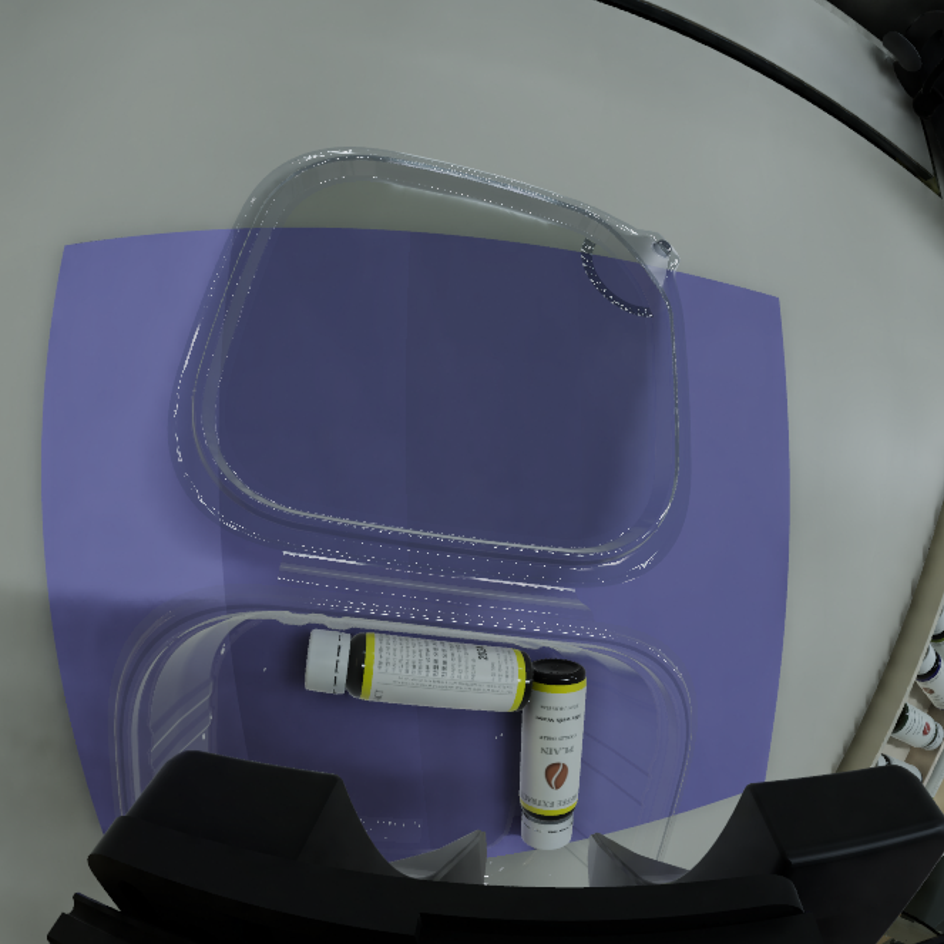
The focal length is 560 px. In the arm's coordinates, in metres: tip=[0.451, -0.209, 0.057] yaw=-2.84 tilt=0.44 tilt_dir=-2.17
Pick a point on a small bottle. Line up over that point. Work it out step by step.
Small bottle: at (550, 771)
Spot straight below the gripper: (476, 739)
Gap right in the image ≈ 0.023 m
Gap up in the image ≈ -0.005 m
Image right, in the arm's axes = (cos(yaw), sin(yaw)) = (cos(-2.84), sin(-2.84)) = (-0.955, -0.297)
Image up, in the arm's axes = (-sin(yaw), cos(yaw)) = (0.297, -0.955)
Move = gap right × image right + gap up × image up = 0.023 × (-0.955, -0.297) + (-0.005) × (0.297, -0.955) = (-0.023, -0.002) m
Target = tip + move = (0.451, -0.209) + (-0.023, -0.002) = (0.428, -0.211) m
Length of the move = √((-0.023)² + (-0.002)²) = 0.023 m
Already lined up (within 0.02 m)? 0.023 ≥ 0.02, so no
